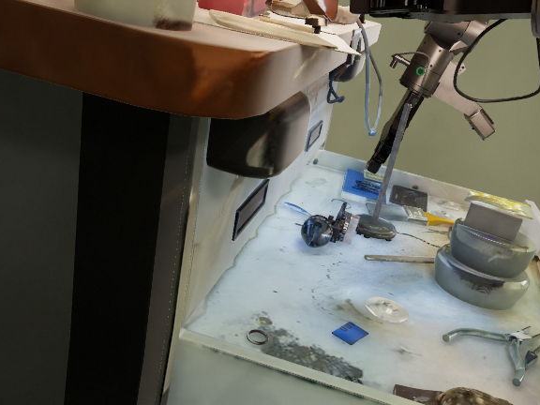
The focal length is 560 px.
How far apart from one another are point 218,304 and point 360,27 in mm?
387

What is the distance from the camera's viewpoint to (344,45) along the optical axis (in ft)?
1.34

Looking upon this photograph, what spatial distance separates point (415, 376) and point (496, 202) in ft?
0.91

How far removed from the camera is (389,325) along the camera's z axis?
0.60 m

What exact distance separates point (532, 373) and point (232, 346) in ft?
1.08

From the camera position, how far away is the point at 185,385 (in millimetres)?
452

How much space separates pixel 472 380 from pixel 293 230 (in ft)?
1.07

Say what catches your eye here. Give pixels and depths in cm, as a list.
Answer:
- clear round disc (393, 315): 61.2 cm
- grey stepped cylinder (508, 251): 64.9 cm
- round stand (377, 224): 83.5 cm

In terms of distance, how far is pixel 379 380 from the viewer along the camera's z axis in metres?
0.51

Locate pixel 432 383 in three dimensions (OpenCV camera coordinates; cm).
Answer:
(15.2, 16.9, 51.8)

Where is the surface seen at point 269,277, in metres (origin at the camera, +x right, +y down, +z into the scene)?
(0.000, 0.086, 0.647)

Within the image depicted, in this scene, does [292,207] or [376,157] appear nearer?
[292,207]

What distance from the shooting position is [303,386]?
0.42 m

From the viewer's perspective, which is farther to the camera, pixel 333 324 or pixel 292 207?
pixel 292 207

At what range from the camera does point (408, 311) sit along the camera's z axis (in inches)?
24.98

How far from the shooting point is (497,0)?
41.9cm

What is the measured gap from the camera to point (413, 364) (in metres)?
0.54

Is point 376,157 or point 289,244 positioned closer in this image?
point 289,244
